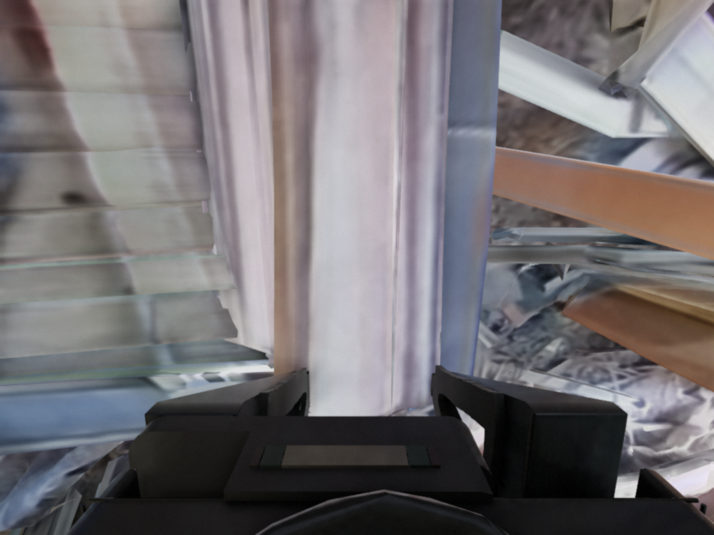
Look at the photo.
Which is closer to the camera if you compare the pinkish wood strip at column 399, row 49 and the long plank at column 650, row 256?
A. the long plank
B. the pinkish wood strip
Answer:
B.
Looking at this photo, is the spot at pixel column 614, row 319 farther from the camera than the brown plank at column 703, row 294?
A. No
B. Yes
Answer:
B.
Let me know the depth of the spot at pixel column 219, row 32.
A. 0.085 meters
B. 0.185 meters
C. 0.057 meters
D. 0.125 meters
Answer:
D.
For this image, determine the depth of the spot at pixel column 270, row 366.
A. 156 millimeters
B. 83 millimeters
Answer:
A.
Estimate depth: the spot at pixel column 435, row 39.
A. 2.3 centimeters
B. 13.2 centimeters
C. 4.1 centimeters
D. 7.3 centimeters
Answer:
B.
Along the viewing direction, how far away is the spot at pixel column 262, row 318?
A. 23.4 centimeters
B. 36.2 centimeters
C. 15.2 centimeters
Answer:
C.
